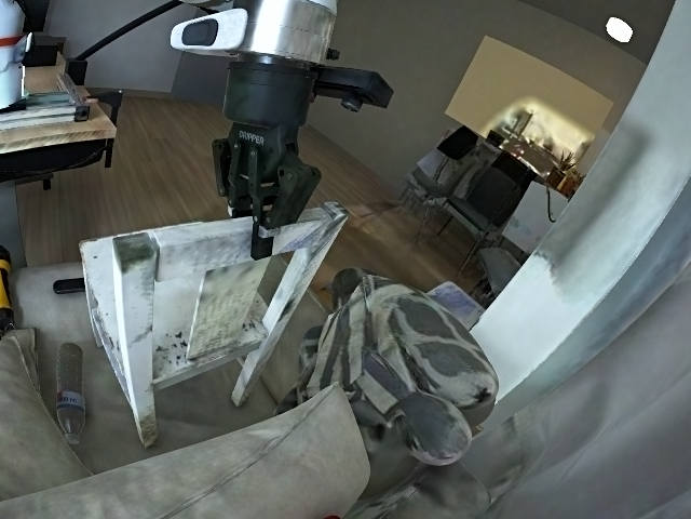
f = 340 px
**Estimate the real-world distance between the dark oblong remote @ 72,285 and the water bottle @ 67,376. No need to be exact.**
0.23 m

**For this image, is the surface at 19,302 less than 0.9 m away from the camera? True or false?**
true

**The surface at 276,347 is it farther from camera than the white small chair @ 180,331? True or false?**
true

